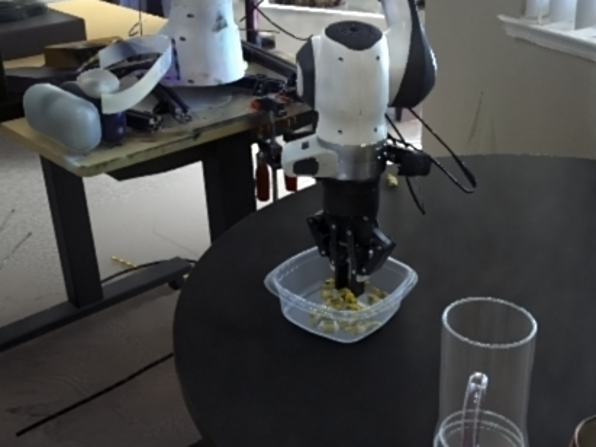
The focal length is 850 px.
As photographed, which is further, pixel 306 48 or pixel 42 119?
pixel 42 119

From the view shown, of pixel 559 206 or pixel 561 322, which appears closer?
pixel 561 322

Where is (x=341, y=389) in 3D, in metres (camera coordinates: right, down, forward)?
(0.050, 0.190, 0.982)

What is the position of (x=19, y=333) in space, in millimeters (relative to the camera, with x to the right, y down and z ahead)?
(-736, 288, 2299)

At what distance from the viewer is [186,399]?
3.215 ft

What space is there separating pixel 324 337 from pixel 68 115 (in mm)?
574

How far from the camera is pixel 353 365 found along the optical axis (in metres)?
1.024

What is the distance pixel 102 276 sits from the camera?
2717mm

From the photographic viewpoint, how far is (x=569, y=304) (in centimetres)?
113.3

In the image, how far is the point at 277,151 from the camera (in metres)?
1.497

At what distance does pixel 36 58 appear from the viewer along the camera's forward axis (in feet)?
6.350

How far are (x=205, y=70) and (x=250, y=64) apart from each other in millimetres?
292

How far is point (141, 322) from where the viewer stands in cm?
247.3

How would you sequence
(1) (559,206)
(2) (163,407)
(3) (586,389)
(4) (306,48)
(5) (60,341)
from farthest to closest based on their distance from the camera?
(5) (60,341) > (2) (163,407) > (1) (559,206) > (4) (306,48) > (3) (586,389)

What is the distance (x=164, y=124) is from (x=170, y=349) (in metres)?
1.012

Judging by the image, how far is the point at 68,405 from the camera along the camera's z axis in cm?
214.9

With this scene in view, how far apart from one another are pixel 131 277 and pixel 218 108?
1104 millimetres
